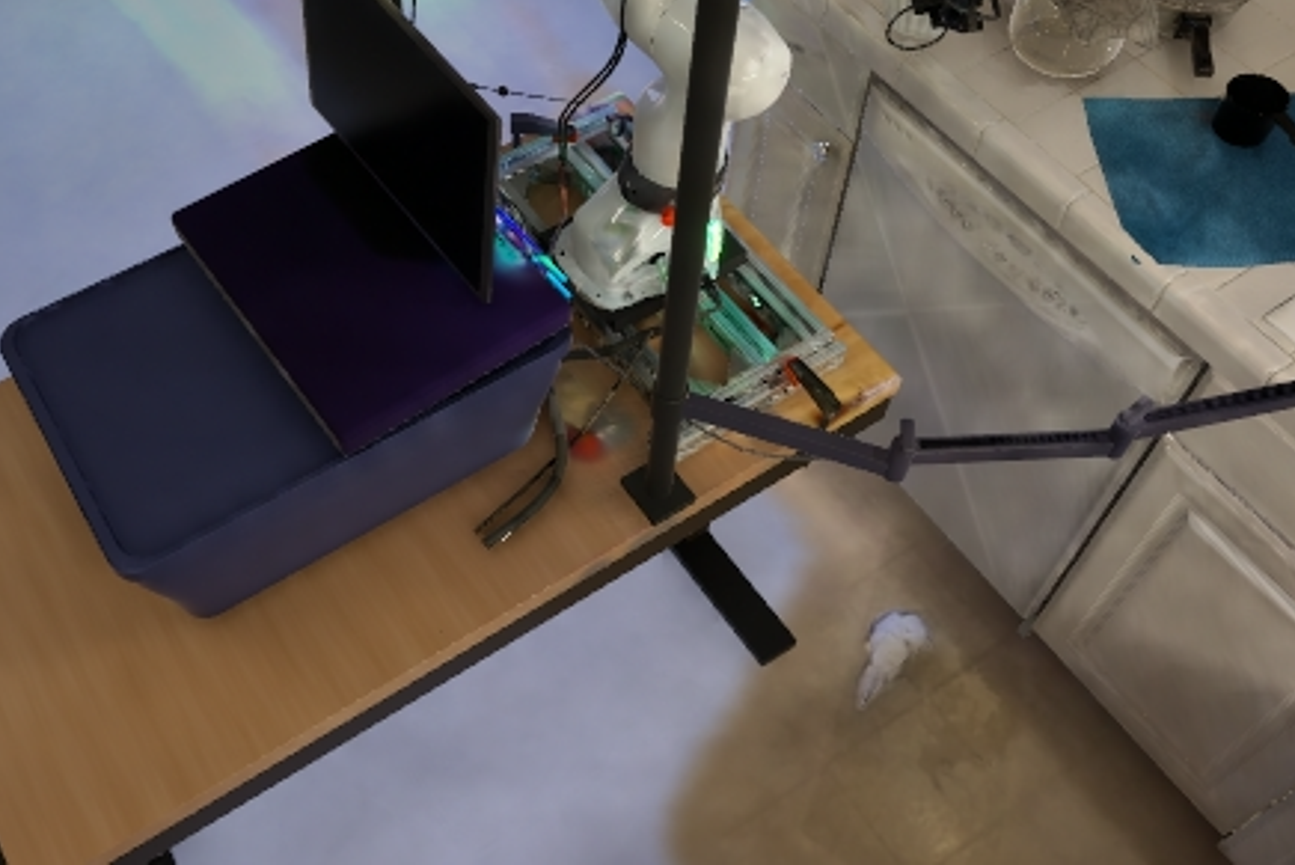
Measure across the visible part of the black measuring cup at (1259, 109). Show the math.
Real size ≈ 9.3 cm
Endpoints: (1259, 74), (1259, 144)
Apparent size = 144 − 74 = 70 px
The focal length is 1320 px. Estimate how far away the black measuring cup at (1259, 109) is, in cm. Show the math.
Distance = focal length × real size / apparent size = 1320 × 9.3 / 70 = 175.4 cm
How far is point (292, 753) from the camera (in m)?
1.406
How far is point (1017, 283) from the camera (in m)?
1.805
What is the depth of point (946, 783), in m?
2.169
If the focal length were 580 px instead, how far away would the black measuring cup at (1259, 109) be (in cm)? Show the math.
Distance = focal length × real size / apparent size = 580 × 9.3 / 70 = 77.1 cm
